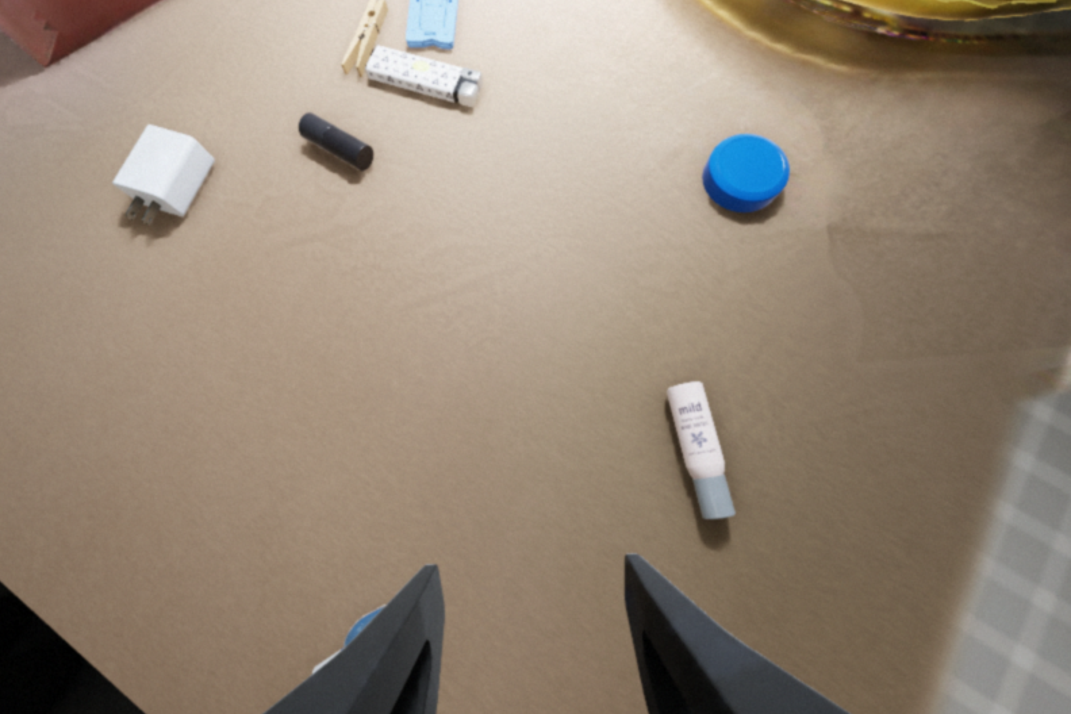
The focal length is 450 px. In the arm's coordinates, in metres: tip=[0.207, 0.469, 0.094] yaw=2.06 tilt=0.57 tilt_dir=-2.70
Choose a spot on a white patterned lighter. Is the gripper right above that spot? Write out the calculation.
White patterned lighter: pixel (460, 85)
Going straight down, the gripper lands at: (526, 519)
Offset right in the picture ≈ -0.025 m
Offset up in the picture ≈ 0.290 m
Picture right, in the arm's axes = (cos(yaw), sin(yaw)) = (cos(2.06), sin(2.06)) = (-0.470, 0.883)
Picture up, in the arm's axes = (-sin(yaw), cos(yaw)) = (-0.883, -0.470)
Move = offset right · picture right + offset up · picture up = -0.025 · (-0.470, 0.883) + 0.290 · (-0.883, -0.470) = (-0.244, -0.158) m
Goal = tip + move = (0.207, 0.469) + (-0.244, -0.158) = (-0.037, 0.311) m
Distance to move = √((-0.244)² + (-0.158)²) = 0.291 m
Lined up (within 0.02 m)? 0.291 ≥ 0.02, so no
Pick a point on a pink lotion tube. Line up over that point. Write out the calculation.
Pink lotion tube: pixel (686, 406)
Going straight down, the gripper lands at: (526, 519)
Offset right in the picture ≈ 0.091 m
Offset up in the picture ≈ 0.054 m
Picture right, in the arm's axes = (cos(yaw), sin(yaw)) = (cos(2.06), sin(2.06)) = (-0.470, 0.883)
Picture up, in the arm's axes = (-sin(yaw), cos(yaw)) = (-0.883, -0.470)
Move = offset right · picture right + offset up · picture up = 0.091 · (-0.470, 0.883) + 0.054 · (-0.883, -0.470) = (-0.090, 0.055) m
Goal = tip + move = (0.207, 0.469) + (-0.090, 0.055) = (0.117, 0.524) m
Distance to move = √((-0.090)² + 0.055²) = 0.105 m
Lined up before moving (within 0.02 m)? 0.105 ≥ 0.02, so no
